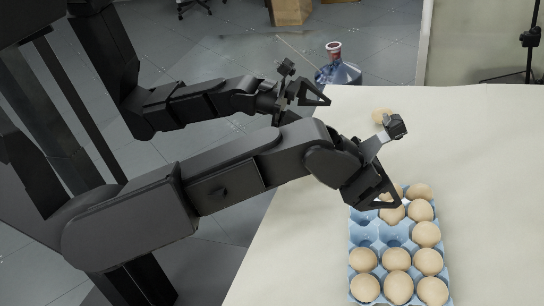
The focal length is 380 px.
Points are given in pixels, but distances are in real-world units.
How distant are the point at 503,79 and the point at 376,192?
1024 millimetres

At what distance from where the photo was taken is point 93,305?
4.296 ft

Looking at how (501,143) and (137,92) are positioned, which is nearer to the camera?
(501,143)

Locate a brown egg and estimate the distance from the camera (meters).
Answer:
(360,285), 0.547 meters

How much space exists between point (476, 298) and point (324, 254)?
235mm

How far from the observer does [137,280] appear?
117.3 centimetres

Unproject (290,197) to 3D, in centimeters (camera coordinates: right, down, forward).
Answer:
(3.8, 9.2, 78.4)

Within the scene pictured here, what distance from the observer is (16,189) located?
480 millimetres

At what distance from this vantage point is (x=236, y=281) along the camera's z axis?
653 mm

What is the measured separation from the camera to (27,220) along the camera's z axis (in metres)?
0.490

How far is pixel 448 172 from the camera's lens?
75.3cm

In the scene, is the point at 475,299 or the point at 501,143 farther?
the point at 501,143

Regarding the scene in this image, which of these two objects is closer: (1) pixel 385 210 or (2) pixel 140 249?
(2) pixel 140 249

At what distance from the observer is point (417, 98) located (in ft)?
3.184

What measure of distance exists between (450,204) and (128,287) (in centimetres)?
84.7

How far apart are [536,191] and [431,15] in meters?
1.084

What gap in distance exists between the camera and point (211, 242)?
1424 mm

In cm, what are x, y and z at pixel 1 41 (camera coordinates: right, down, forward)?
(-41.3, -17.0, 58.6)
